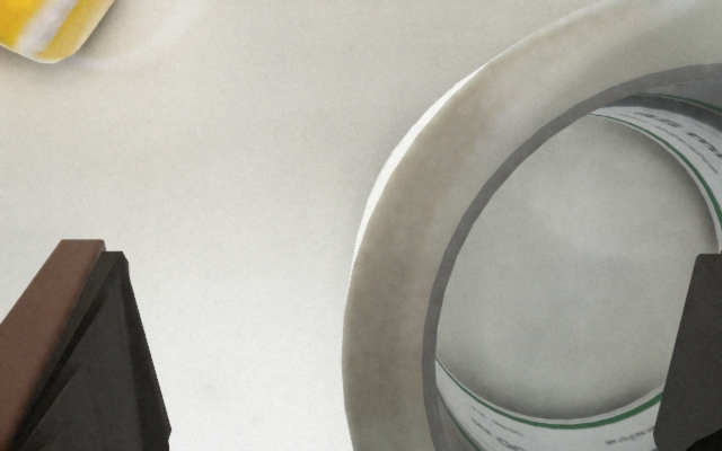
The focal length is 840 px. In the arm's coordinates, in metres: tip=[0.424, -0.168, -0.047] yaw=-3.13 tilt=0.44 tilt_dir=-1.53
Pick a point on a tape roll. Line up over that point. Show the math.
Tape roll: at (456, 135)
Where the gripper would land: (401, 296)
Offset right in the picture ≈ 0.007 m
Offset up in the picture ≈ 0.023 m
Picture right, in the arm's axes = (cos(yaw), sin(yaw)) = (cos(-3.13), sin(-3.13)) = (-1.000, -0.012)
Picture up, in the arm's axes = (-sin(yaw), cos(yaw)) = (0.012, -1.000)
Move = offset right · picture right + offset up · picture up = 0.007 · (-1.000, -0.012) + 0.023 · (0.012, -1.000) = (-0.007, -0.023) m
Goal = tip + move = (0.424, -0.168) + (-0.007, -0.023) = (0.417, -0.191) m
Distance to move = √((-0.007)² + (-0.023)²) = 0.024 m
Lined up to begin with (within 0.02 m)? 0.024 ≥ 0.02, so no
